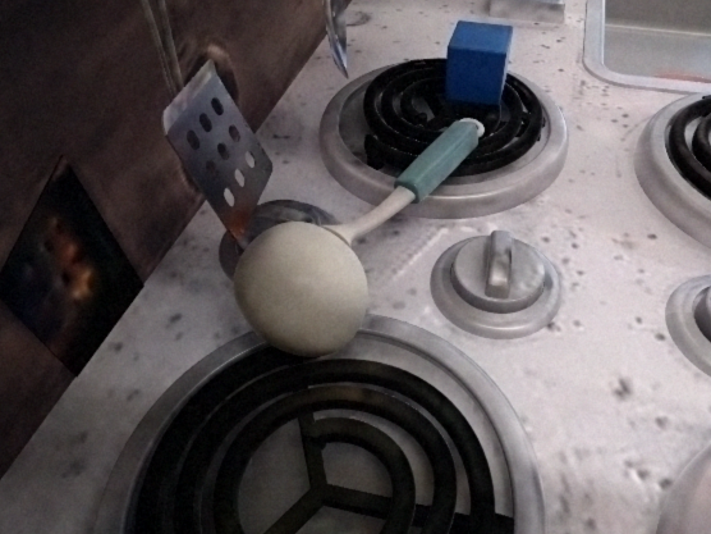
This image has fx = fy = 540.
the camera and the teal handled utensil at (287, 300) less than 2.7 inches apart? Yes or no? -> No.
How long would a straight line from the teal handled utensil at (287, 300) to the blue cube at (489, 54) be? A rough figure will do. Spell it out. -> Seven inches.
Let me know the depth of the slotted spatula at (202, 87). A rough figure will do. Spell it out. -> Six inches.
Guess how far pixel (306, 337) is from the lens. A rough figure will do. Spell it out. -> Seven inches.
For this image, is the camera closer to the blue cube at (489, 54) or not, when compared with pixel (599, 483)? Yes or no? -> No.
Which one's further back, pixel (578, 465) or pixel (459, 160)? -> Pixel (459, 160).
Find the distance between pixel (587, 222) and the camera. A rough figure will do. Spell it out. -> Ten inches.
